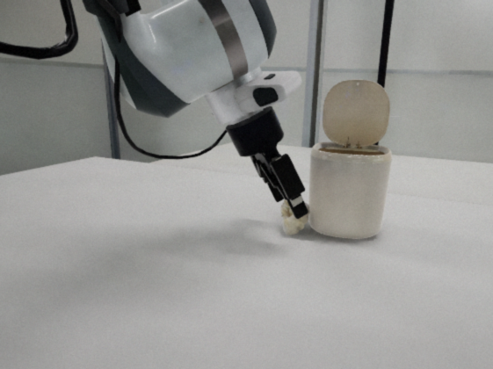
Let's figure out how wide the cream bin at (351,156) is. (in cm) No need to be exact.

13 centimeters

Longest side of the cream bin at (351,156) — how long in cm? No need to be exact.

27 centimeters

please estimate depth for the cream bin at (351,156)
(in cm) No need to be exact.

55 centimeters

